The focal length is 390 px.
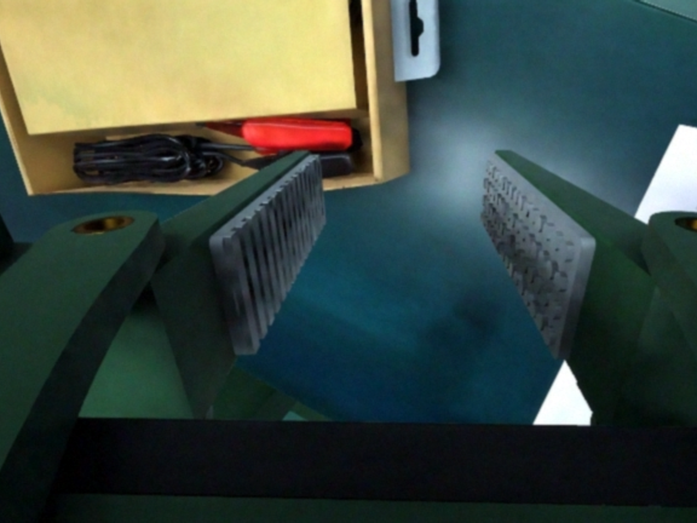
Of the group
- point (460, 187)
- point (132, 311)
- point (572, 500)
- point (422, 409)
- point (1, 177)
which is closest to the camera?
point (572, 500)

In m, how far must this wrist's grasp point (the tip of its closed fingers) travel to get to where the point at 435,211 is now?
0.145

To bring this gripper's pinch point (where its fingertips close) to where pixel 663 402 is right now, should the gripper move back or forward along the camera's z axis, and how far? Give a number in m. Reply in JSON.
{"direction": "back", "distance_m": 0.077}

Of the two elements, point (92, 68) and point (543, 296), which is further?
point (92, 68)

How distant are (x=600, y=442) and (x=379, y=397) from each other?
12.43 inches

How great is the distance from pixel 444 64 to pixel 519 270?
7.69 inches

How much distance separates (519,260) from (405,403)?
0.864ft

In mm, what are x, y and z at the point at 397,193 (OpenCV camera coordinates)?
(35, -47, 264)

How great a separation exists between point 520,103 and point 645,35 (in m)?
0.068

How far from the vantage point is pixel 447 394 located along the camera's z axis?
29.5 cm

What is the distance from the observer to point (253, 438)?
0.025m

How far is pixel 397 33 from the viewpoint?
20.9 cm

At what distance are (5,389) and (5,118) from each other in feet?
1.140

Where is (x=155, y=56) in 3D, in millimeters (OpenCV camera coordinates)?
(-107, -116, 233)

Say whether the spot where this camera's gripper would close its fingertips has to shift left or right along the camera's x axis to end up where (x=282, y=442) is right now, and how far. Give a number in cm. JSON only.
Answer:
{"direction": "left", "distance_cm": 2.1}

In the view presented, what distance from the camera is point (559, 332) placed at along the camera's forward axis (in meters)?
0.058

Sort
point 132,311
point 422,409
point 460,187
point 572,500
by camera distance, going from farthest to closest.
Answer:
point 422,409 > point 460,187 > point 132,311 > point 572,500

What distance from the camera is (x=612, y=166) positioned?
210mm

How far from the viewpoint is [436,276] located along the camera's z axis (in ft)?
0.888

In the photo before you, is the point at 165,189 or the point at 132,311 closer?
the point at 132,311

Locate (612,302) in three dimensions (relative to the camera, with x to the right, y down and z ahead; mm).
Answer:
(34, 5, 46)

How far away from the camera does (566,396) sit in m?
0.257

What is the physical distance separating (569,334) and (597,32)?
220mm

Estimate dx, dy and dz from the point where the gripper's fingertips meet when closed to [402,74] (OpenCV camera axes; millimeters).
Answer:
(14, -82, 95)

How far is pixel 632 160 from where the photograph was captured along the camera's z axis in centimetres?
20.5

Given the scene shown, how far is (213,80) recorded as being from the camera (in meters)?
0.224
